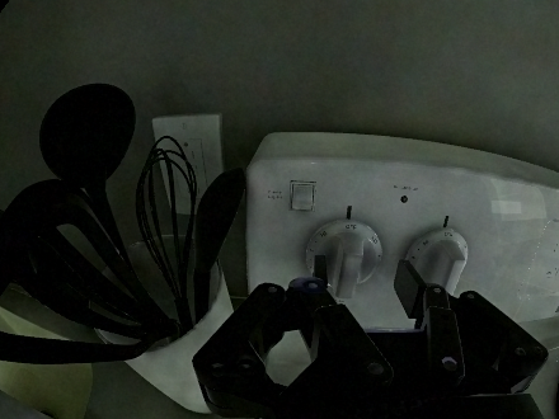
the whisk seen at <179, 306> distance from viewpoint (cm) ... 22
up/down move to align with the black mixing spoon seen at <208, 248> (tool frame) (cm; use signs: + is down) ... -1
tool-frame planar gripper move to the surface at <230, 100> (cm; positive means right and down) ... [-11, -12]
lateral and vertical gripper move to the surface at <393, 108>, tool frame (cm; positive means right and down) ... [4, -11]
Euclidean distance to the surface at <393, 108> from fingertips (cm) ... 15
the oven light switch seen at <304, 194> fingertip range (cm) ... 6
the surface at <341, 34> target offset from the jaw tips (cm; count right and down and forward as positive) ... [-1, -17, 7]
